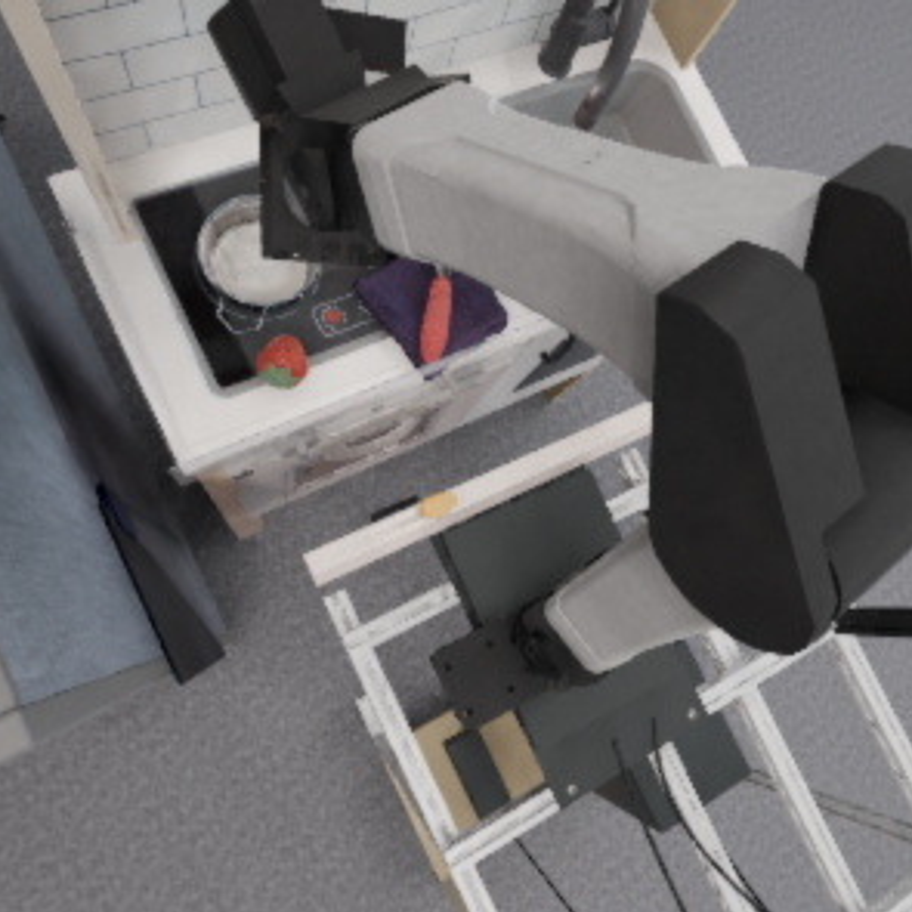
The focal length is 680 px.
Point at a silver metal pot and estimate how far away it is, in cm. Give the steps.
Position in the image: (239, 264)
Endpoints: (204, 219), (285, 308)
Apparent span = sqrt((285 - 204)**2 + (308 - 219)**2) = 120 px
True span ~ 9.7 cm
Distance from the camera = focal length * true span / apparent span = 680 * 9.7 / 120 = 55.0 cm
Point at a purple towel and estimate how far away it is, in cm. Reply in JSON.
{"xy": [397, 282], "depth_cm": 61.1}
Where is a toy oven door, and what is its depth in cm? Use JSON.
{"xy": [332, 449], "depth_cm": 73.9}
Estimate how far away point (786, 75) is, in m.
1.610
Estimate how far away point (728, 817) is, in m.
1.280
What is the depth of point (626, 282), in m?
0.200
